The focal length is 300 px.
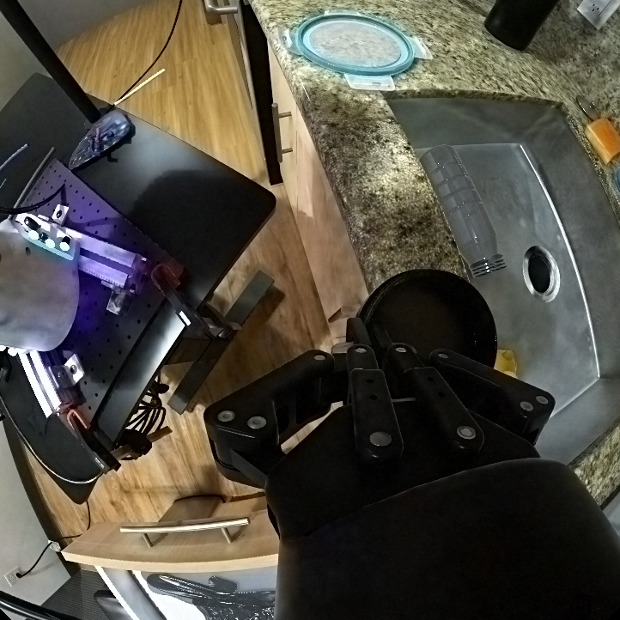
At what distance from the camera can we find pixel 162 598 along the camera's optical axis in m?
0.308

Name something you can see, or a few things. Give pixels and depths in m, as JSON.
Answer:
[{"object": "lid", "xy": [352, 48], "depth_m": 0.283}, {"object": "orange sponge", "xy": [601, 141], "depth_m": 0.273}, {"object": "dark green bottle", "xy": [507, 33], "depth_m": 0.287}]

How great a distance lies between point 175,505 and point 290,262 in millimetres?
1083

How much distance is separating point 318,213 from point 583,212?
53.2cm

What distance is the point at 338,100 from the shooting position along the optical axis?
10.81 inches

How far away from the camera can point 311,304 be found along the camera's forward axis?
3.634 ft

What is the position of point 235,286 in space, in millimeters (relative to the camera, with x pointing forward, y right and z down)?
(1106, -281, -89)

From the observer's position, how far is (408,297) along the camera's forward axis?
0.190 m

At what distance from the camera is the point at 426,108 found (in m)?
0.327

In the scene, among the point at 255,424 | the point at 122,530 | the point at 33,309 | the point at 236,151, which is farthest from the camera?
the point at 236,151

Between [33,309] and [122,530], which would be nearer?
[33,309]

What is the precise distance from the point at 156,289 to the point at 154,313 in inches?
1.22

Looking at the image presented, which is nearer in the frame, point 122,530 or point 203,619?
point 122,530

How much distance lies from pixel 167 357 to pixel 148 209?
214mm

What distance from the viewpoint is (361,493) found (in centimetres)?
6.1

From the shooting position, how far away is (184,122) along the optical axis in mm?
1191

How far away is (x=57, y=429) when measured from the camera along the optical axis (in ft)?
1.083

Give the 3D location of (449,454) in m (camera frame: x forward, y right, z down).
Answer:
(0.069, 0.038, 0.040)
